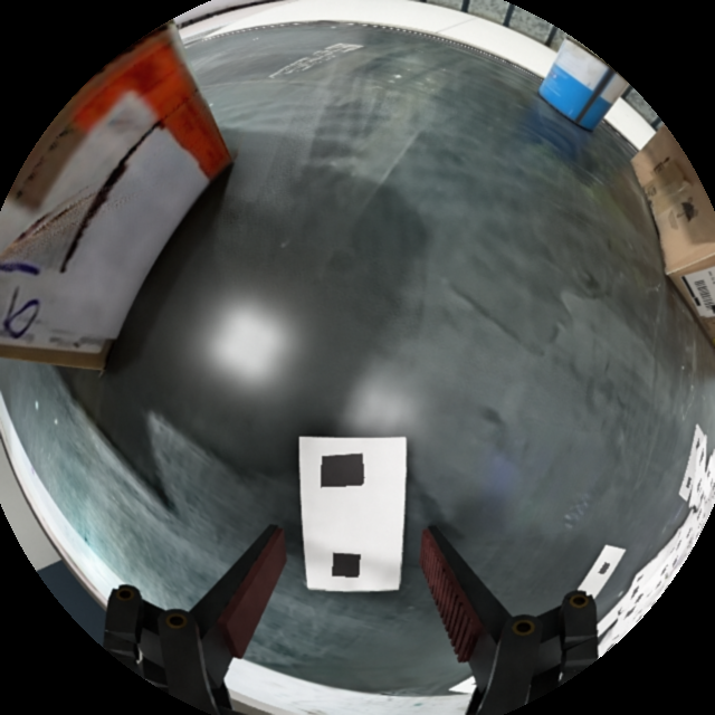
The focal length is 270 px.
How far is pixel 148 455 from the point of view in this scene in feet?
0.40

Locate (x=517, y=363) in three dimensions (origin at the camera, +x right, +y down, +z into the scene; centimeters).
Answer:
(9.0, 0.3, 13.2)

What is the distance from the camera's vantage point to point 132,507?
0.12 metres

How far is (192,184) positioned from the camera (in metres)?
0.13

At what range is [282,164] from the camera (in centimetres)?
15.1

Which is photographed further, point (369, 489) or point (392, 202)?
point (392, 202)

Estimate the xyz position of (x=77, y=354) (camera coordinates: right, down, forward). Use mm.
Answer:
(-176, -2, 100)

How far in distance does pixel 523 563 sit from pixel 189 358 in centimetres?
24.6

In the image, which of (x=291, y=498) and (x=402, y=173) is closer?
(x=291, y=498)

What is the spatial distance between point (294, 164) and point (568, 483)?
11.23 inches

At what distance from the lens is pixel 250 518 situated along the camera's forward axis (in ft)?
0.39

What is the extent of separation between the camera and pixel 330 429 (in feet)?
0.42

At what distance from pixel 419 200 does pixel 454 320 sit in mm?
82

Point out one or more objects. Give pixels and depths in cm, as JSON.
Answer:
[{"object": "white card", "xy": [349, 524], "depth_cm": 11.1}]

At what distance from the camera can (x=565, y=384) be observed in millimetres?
130

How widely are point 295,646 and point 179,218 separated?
316mm

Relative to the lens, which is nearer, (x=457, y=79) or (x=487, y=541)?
(x=487, y=541)

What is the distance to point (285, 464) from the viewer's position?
124 millimetres
